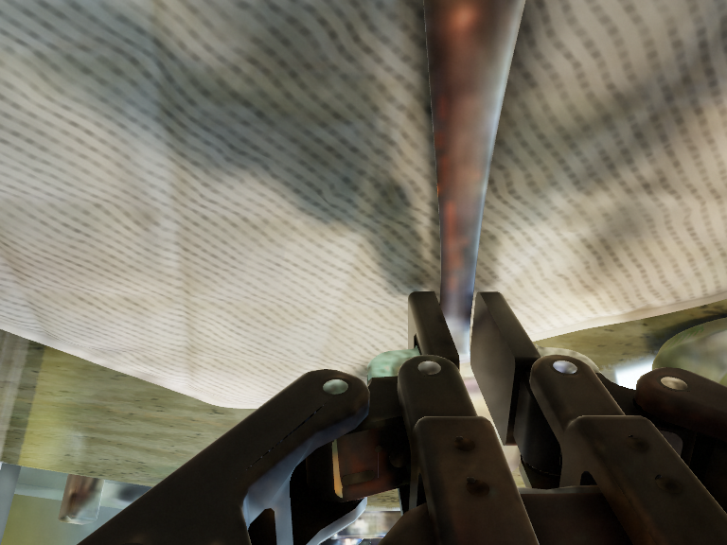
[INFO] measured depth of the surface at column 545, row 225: 14 cm
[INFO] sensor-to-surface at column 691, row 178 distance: 13 cm
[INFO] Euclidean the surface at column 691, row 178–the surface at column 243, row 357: 14 cm
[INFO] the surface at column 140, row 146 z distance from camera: 12 cm
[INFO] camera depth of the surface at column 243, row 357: 21 cm
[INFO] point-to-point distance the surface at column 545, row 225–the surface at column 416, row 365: 4 cm
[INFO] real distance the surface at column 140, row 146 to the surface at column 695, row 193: 11 cm
